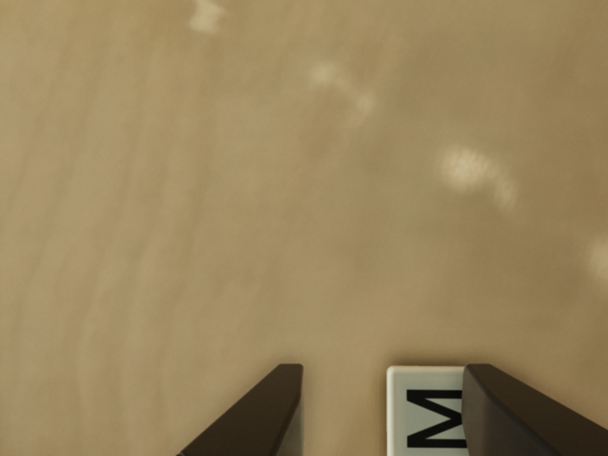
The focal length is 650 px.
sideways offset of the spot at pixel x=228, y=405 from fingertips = 0.028 meters to the left
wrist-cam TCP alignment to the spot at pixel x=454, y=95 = 0.018 meters to the right; 0.046 meters up
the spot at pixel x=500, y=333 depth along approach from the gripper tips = 0.024 meters
